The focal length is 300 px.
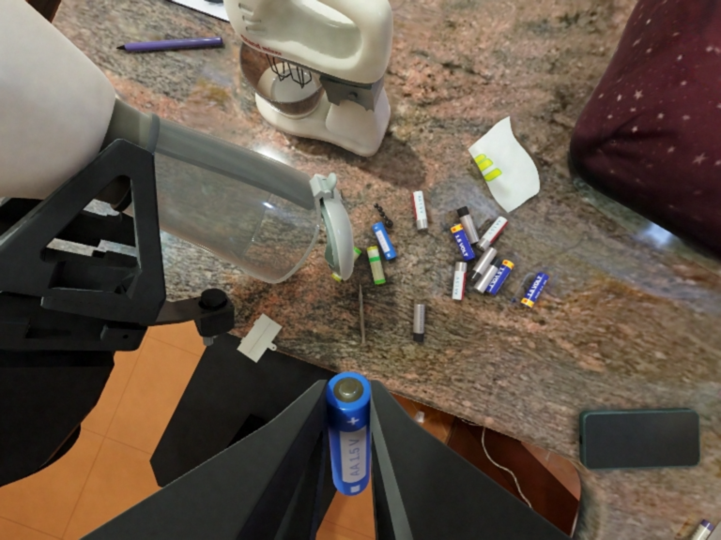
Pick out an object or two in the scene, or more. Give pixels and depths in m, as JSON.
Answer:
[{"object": "white wavy sheet", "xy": [516, 172], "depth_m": 0.403}, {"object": "blue battery", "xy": [343, 414], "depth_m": 0.085}, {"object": "black phone", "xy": [663, 432], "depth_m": 0.402}]

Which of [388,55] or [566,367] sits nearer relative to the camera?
[388,55]

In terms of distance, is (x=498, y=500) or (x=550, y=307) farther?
(x=550, y=307)

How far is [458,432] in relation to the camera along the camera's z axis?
4.049 ft

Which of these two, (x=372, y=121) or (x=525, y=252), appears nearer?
(x=372, y=121)

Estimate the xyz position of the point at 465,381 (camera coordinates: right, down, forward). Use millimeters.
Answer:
(141, 150, 405)

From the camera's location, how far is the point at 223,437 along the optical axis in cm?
99.9

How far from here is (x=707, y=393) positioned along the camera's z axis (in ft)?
1.36

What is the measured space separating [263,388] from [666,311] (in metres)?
1.01

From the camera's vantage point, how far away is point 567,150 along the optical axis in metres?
0.41

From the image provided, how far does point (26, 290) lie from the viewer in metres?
0.12

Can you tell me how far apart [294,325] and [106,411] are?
4.486 feet

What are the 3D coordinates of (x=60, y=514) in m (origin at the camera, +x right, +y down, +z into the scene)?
(-1.222, 0.997, 1.223)

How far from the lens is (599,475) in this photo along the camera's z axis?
1.343 ft

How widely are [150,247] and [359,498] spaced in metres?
1.48

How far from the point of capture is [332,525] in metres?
1.26

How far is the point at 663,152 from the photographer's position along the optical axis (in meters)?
0.30

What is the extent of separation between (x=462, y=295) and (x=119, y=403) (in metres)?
1.50
